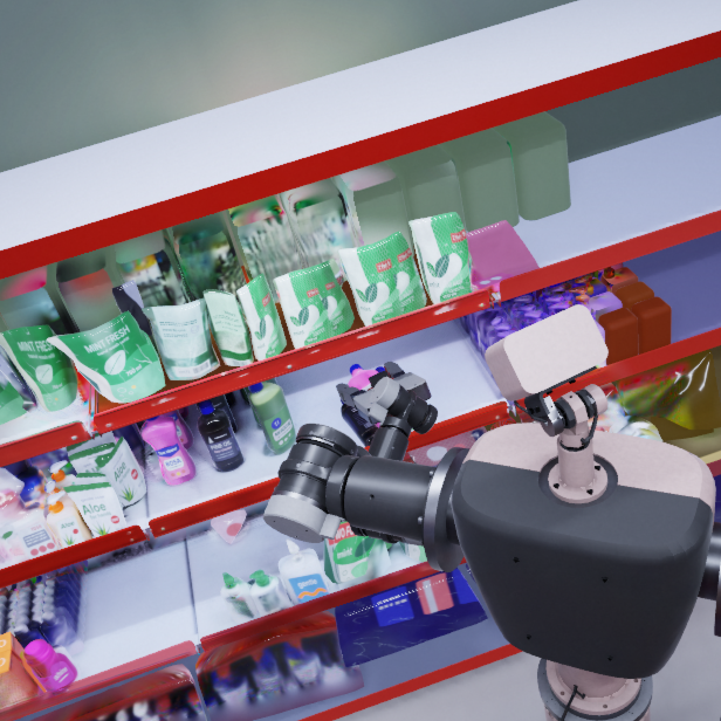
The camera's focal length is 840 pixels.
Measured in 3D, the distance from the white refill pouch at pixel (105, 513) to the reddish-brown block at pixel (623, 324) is 1.23 m.
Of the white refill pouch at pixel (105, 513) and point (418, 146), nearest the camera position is point (418, 146).
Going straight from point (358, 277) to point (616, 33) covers 0.74 m.
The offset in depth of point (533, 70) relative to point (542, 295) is -0.39 m.
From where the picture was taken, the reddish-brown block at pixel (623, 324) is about 1.92 m away.
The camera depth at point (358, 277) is 1.69 m.
